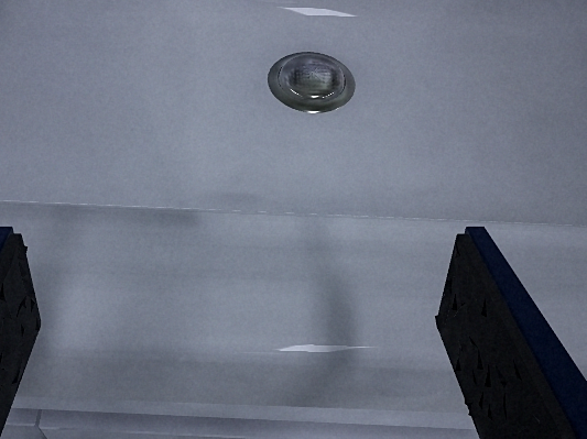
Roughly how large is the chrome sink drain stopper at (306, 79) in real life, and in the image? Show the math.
True size ~ 5.0 cm
Opposite edges: (278, 79), (344, 79)
Size in the image = 344 - 278 = 66 px
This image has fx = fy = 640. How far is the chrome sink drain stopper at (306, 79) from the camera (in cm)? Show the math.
Distance = focal length * true size / size in the image = 640 * 5.0 / 66 = 48.5 cm
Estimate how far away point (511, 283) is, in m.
0.115
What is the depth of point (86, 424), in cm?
36.8
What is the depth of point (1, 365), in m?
0.119
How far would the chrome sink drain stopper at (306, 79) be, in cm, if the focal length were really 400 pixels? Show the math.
Distance = focal length * true size / size in the image = 400 * 5.0 / 66 = 30.3 cm
